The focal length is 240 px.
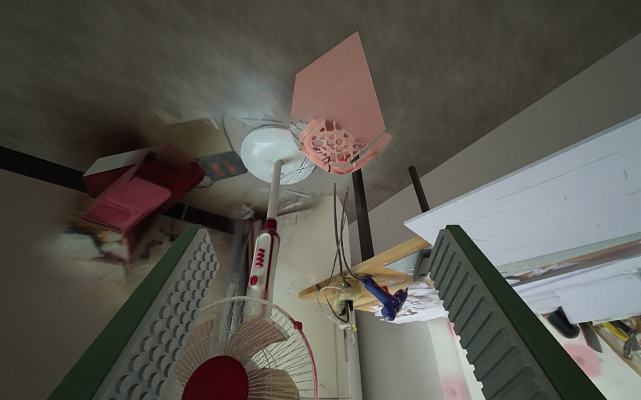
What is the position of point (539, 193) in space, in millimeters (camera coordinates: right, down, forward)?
(287, -9, 312)

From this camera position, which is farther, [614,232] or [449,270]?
[614,232]

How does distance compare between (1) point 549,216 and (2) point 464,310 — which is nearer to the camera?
(2) point 464,310

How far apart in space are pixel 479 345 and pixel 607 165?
360 mm

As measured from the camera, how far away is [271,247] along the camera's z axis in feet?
2.768

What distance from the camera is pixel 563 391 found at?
0.047m

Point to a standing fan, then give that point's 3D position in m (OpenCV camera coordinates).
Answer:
(265, 147), at (-0.249, -0.237, 1.077)

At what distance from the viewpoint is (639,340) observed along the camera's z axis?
47.1cm

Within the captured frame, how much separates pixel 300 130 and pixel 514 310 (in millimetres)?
742

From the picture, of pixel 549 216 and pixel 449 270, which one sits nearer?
pixel 449 270

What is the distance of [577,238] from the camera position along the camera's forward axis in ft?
1.346

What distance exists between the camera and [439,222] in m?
0.368

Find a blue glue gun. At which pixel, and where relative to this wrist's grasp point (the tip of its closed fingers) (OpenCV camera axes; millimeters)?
(391, 303), offset (163, 229, 443)

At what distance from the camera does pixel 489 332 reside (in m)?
0.062

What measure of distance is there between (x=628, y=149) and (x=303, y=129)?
0.647 meters

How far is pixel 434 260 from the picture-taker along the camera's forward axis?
3.70 inches

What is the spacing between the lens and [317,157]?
2.689ft

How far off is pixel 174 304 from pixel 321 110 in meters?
0.693

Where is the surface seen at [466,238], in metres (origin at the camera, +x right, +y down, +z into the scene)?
(0.051, 0.013, 0.083)
